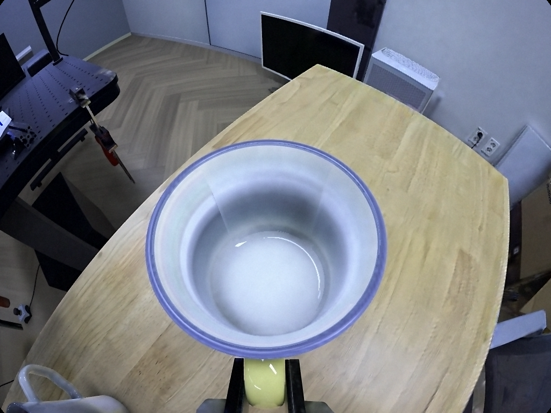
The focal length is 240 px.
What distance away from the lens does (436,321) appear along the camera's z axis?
0.697 ft

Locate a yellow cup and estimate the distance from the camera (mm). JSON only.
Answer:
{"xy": [235, 213], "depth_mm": 145}

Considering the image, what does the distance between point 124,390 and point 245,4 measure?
2.046m

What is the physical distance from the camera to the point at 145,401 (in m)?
0.161

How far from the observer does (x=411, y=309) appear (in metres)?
0.222

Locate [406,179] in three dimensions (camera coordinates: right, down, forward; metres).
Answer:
(0.195, -0.040, 0.311)

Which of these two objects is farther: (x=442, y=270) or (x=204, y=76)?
(x=204, y=76)

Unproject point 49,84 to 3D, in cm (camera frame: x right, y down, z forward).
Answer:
(-57.2, -31.0, 33.8)

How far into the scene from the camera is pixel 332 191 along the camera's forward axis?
0.112m

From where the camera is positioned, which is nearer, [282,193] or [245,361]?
[245,361]

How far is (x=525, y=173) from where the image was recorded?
2.703 feet

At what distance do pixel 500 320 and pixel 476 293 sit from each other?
46.78 inches

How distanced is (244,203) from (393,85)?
3.731ft

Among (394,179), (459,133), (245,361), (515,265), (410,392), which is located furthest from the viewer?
(459,133)

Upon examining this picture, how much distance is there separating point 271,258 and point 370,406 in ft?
0.662

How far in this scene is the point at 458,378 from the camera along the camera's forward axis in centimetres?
17.2

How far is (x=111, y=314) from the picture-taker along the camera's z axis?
0.206 metres

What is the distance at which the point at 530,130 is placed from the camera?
26.46 inches
